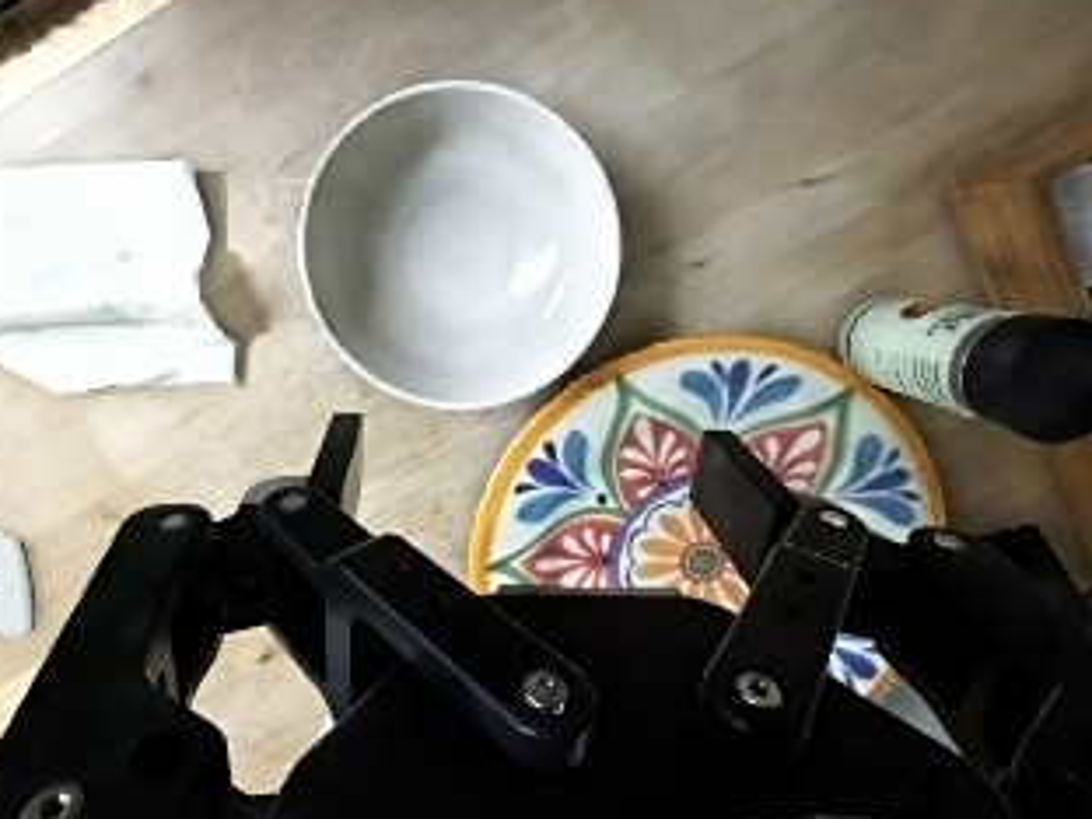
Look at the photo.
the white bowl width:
0.145 m
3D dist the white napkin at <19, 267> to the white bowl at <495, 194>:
0.236 m
